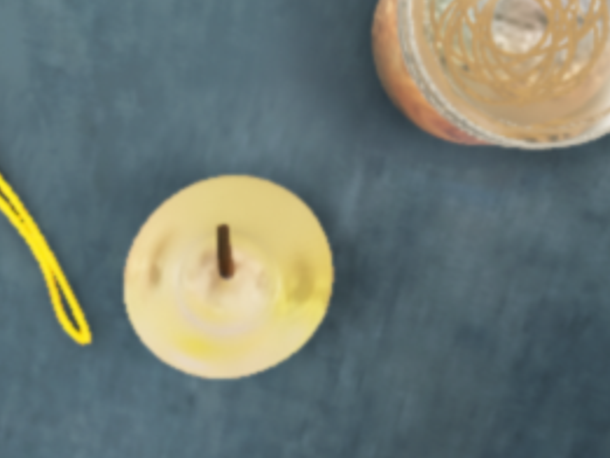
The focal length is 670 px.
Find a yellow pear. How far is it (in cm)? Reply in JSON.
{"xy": [192, 288], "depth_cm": 17.3}
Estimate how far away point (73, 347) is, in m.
0.265
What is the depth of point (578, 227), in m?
0.260
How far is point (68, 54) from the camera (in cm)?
25.7
